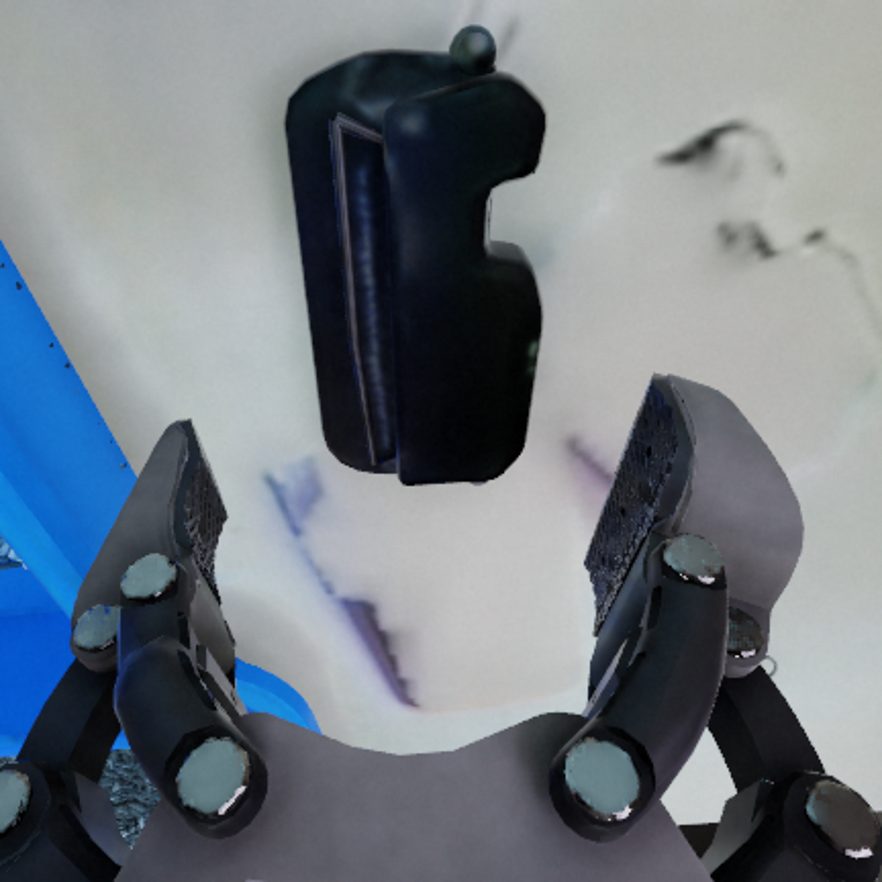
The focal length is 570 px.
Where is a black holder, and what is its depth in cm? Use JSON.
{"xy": [388, 299], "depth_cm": 14.5}
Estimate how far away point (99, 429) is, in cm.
18.3
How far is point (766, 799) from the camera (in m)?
0.074
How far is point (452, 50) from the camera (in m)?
0.116
